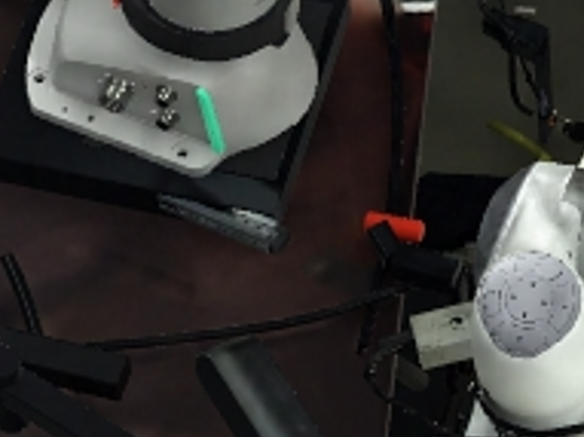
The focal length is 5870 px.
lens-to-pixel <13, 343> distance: 4.41 meters
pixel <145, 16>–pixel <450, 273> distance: 0.30 meters
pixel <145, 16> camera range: 4.41 meters
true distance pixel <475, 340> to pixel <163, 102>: 0.61 meters
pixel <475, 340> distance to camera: 3.91 meters
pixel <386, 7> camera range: 4.58 meters
